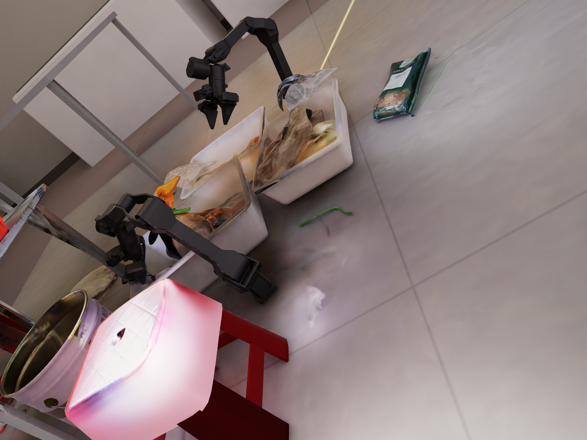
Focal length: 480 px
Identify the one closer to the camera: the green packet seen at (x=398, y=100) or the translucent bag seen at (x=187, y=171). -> green packet
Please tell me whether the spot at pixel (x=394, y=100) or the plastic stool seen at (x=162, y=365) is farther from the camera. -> spot at pixel (x=394, y=100)
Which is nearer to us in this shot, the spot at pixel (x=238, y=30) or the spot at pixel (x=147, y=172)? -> spot at pixel (x=238, y=30)
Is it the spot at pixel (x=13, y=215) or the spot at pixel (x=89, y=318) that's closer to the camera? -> spot at pixel (x=89, y=318)
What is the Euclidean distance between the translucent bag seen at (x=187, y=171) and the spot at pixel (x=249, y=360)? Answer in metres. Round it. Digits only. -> 1.0
